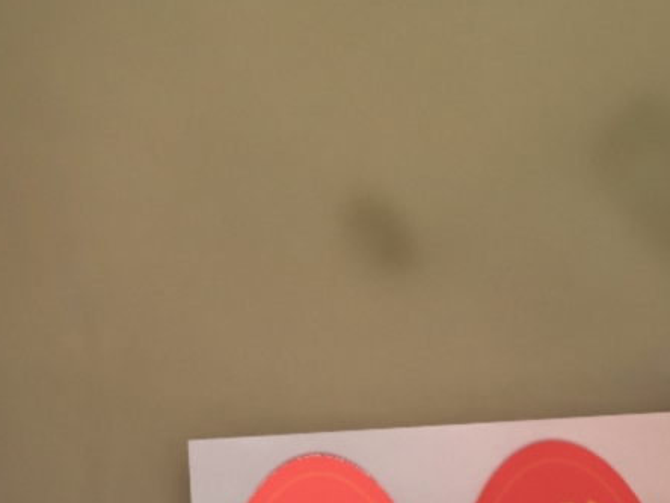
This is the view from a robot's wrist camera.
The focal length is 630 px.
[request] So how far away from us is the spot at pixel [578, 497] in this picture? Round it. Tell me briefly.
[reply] Roughly 4 inches.
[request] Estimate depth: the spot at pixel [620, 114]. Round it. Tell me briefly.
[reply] Looks like 4 inches.
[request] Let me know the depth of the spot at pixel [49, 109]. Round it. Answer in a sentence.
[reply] It's about 4 inches away.
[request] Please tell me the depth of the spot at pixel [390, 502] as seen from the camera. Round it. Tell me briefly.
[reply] Around 4 inches.
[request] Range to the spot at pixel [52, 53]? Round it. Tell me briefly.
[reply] Approximately 4 inches.
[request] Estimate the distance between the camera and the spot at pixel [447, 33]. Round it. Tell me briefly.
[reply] Roughly 4 inches.
